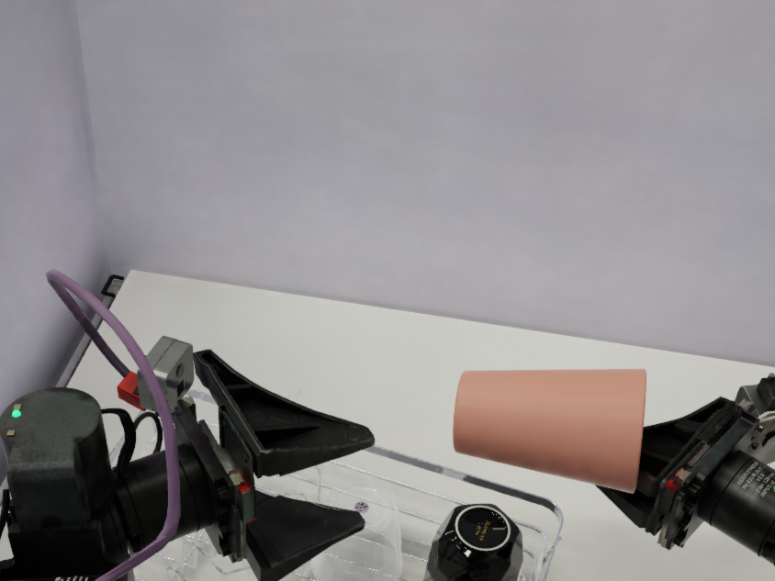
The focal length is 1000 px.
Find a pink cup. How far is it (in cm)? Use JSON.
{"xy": [501, 421], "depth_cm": 69.2}
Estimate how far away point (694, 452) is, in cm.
69.9
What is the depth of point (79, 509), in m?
0.554
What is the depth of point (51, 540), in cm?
56.6
